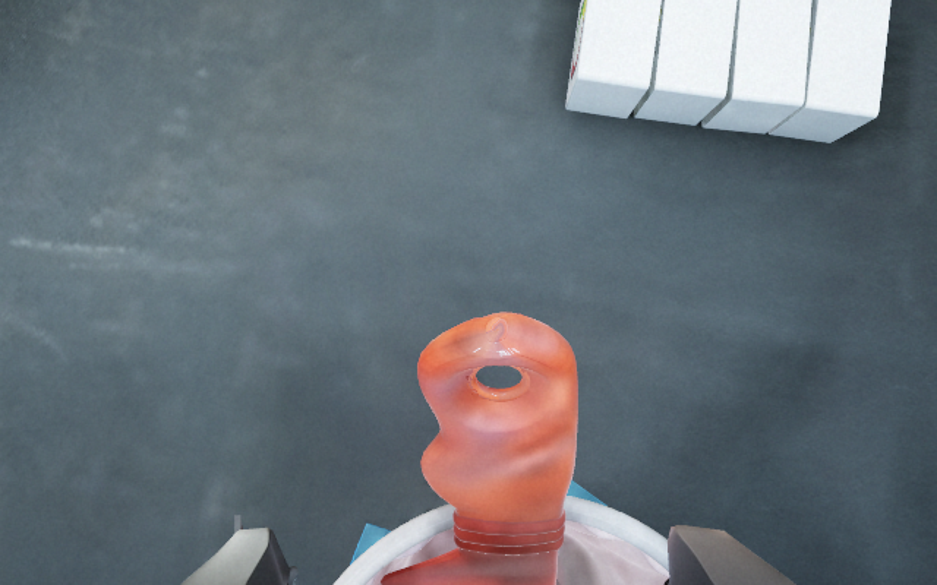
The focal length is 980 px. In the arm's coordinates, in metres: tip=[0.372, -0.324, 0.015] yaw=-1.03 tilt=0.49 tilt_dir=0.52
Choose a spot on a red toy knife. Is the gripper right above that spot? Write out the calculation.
Red toy knife: at (527, 457)
Where the gripper would land: (477, 511)
Offset right in the picture ≈ 0.009 m
Offset up in the picture ≈ 0.012 m
Picture right, in the arm's axes = (cos(yaw), sin(yaw)) = (cos(-1.03), sin(-1.03)) = (0.515, -0.857)
Picture up, in the arm's axes = (-sin(yaw), cos(yaw)) = (0.857, 0.515)
Move = offset right × picture right + offset up × picture up = 0.009 × (0.515, -0.857) + 0.012 × (0.857, 0.515) = (0.015, -0.002) m
New position = tip + move = (0.372, -0.324) + (0.015, -0.002) = (0.387, -0.326) m
Distance to move = √(0.015² + (-0.002)²) = 0.015 m
Lined up (within 0.02 m)? 0.015 < 0.02, so yes
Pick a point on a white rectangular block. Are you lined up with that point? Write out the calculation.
White rectangular block: at (606, 84)
Where the gripper would land: (477, 511)
Offset right in the picture ≈ 0.041 m
Offset up in the picture ≈ 0.111 m
Picture right, in the arm's axes = (cos(yaw), sin(yaw)) = (cos(-1.03), sin(-1.03)) = (0.515, -0.857)
Picture up, in the arm's axes = (-sin(yaw), cos(yaw)) = (0.857, 0.515)
Move = offset right × picture right + offset up × picture up = 0.041 × (0.515, -0.857) + 0.111 × (0.857, 0.515) = (0.116, 0.022) m
New position = tip + move = (0.372, -0.324) + (0.116, 0.022) = (0.488, -0.302) m
Distance to move = √(0.116² + 0.022²) = 0.118 m
Lined up (within 0.02 m)? 0.118 ≥ 0.02, so no
